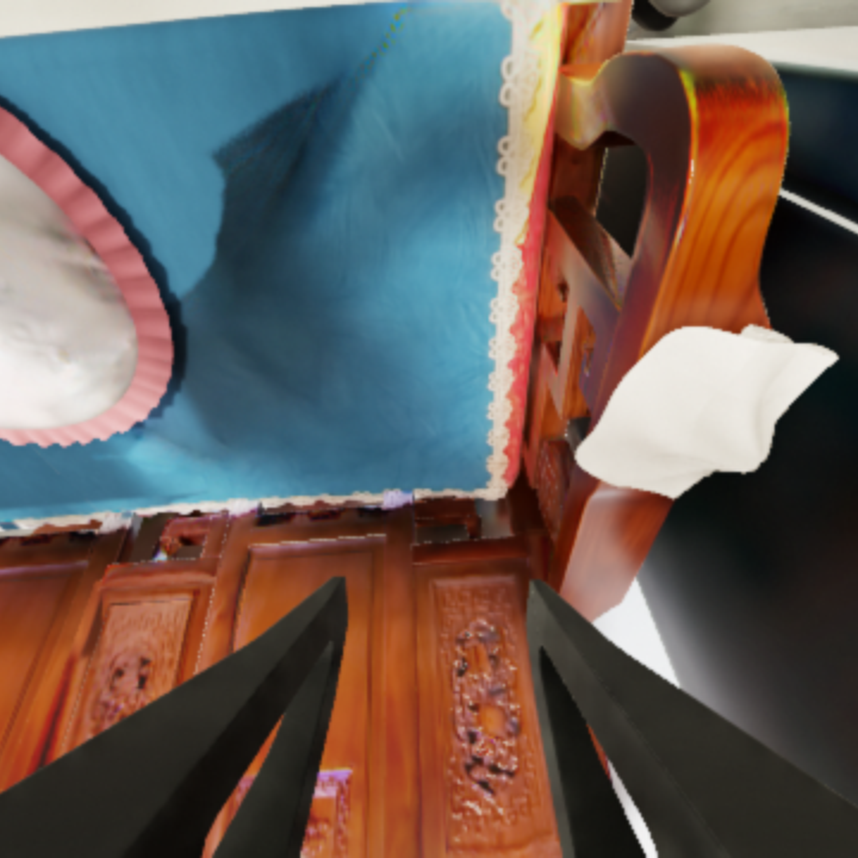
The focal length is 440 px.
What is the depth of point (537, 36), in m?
0.33
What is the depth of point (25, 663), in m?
0.59
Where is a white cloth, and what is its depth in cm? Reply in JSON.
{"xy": [658, 413], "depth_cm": 25.4}
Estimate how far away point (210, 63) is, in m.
0.34
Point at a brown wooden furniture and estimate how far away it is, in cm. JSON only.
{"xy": [711, 232], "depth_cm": 20.6}
